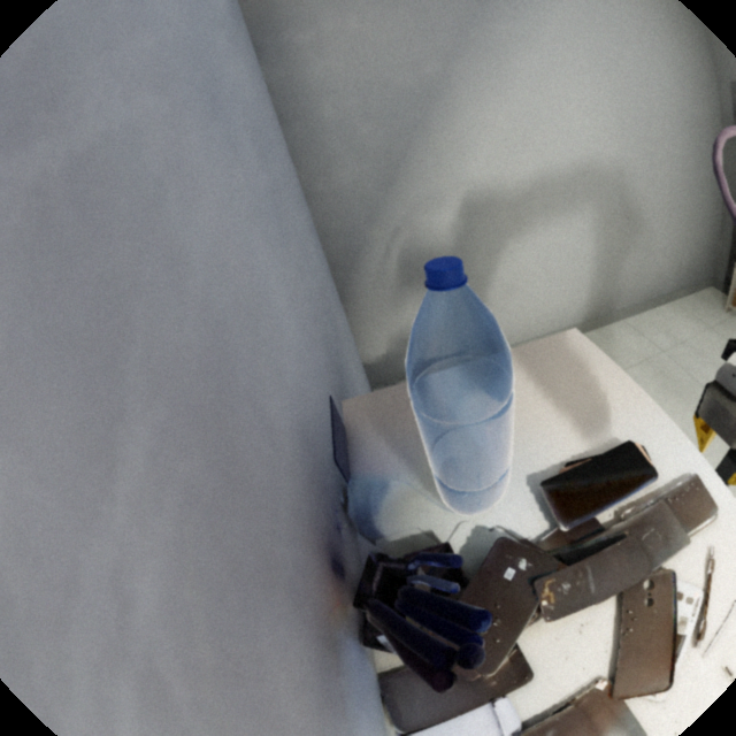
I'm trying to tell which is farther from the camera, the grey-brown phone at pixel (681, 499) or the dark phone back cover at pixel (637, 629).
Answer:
That would be the grey-brown phone.
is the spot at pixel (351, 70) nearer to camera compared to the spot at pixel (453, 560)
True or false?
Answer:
false
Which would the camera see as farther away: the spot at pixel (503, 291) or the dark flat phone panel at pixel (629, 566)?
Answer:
The spot at pixel (503, 291) is further away.
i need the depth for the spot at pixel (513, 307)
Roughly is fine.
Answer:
156 cm, roughly.
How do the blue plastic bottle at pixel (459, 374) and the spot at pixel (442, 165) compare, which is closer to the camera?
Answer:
The blue plastic bottle at pixel (459, 374), it seems.
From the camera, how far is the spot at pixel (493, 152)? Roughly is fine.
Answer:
Estimated at 112 cm.
